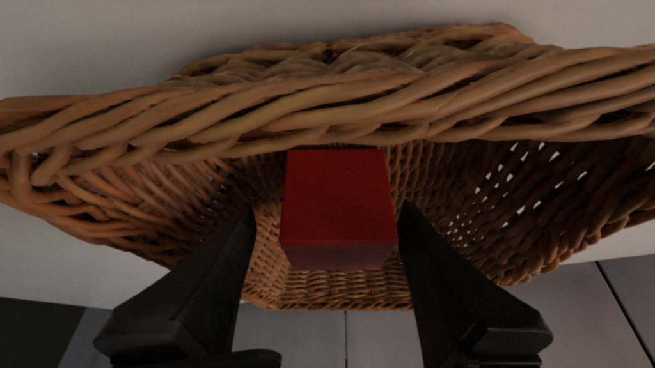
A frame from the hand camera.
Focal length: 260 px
i wonder if the red cube located at (321, 211) is wider than 9cm
=> no
What's the camera depth reading for the red cube located at (321, 211)? No need to be exact.
=> Close to 11cm.
